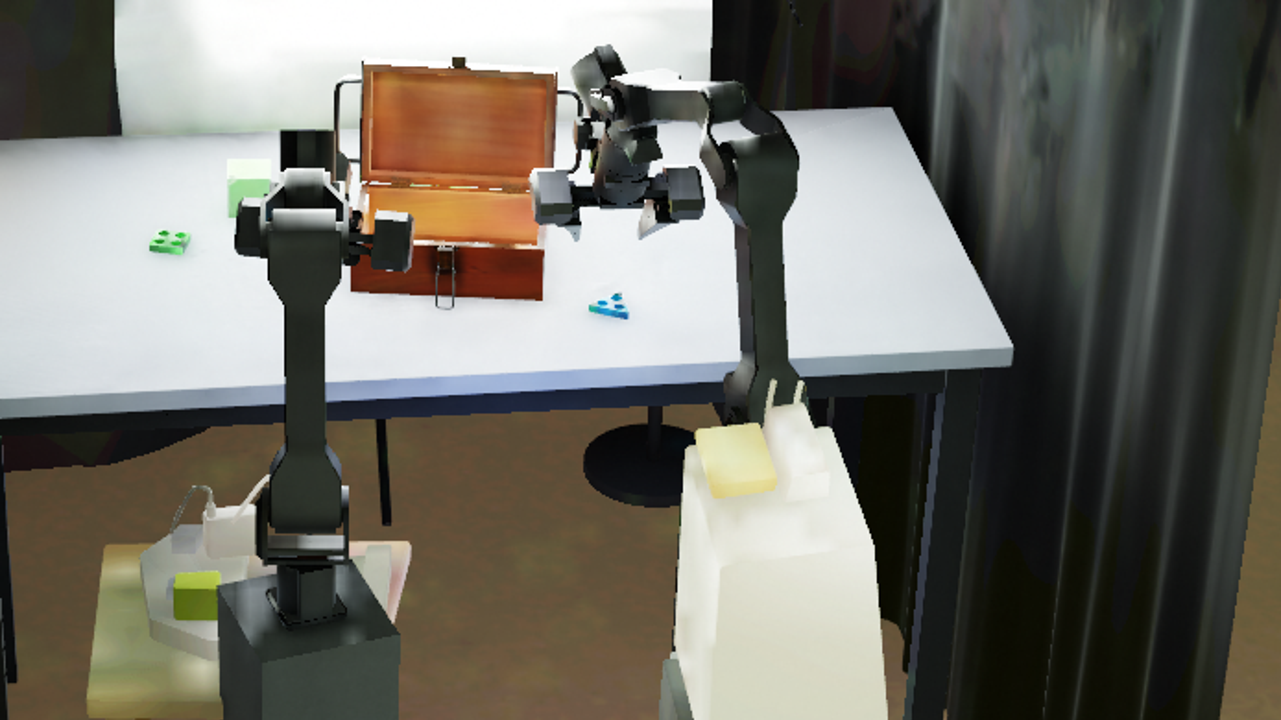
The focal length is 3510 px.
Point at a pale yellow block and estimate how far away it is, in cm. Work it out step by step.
Position in the image: (737, 471)
Edges: (701, 464), (769, 455)
Size in pixels = √((769 - 701)² + (464 - 455)²) = 69 px
Actual size ≈ 6.4 cm
Distance = focal length × actual size / size in pixels = 3510 × 6.4 / 69 = 325.6 cm
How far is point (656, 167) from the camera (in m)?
4.242
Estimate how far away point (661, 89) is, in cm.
358.4
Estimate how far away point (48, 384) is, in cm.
374.7
